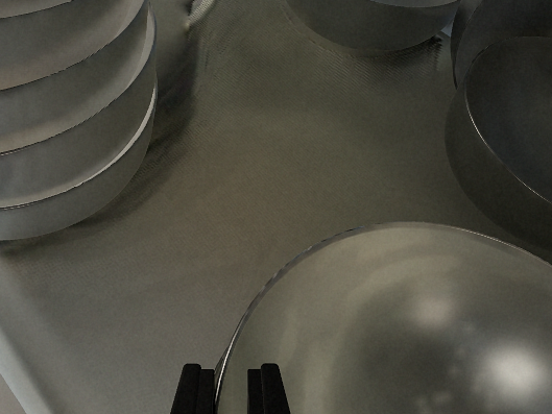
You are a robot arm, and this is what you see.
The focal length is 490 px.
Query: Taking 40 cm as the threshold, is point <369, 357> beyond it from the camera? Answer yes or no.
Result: No
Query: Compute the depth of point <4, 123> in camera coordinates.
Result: 12.4 cm
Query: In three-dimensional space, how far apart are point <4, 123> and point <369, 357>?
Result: 12.7 cm
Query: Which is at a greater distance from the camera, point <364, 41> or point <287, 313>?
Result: Point <364, 41>
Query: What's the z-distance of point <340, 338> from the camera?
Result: 15.1 cm
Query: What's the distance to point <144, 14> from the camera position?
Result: 14.7 cm
